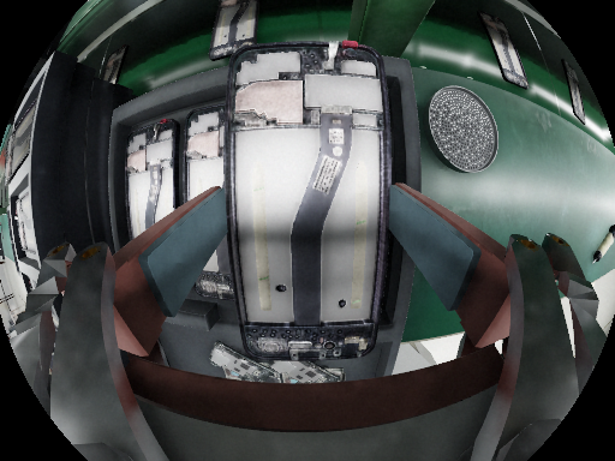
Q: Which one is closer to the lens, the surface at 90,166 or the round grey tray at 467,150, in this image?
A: The surface at 90,166.
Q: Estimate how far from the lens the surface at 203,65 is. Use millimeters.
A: 243 mm.
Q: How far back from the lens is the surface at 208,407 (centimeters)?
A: 1.5 cm.
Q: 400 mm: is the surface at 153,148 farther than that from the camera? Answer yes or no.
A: No.
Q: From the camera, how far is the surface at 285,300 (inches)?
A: 4.2 in.
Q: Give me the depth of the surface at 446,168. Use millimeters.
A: 233 mm.
